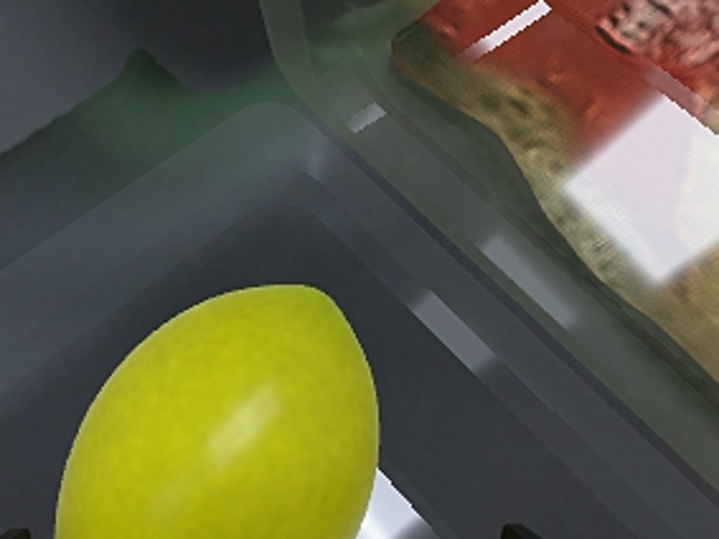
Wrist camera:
estimated depth of the spot at column 212, row 484 ... 9 cm.
the spot at column 250, row 438 to the spot at column 207, row 336 dist ... 2 cm.
camera depth of the spot at column 308, row 395 ... 10 cm.
the spot at column 295, row 372 depth value ... 10 cm.
the spot at column 92, row 430 distance from lens ... 10 cm.
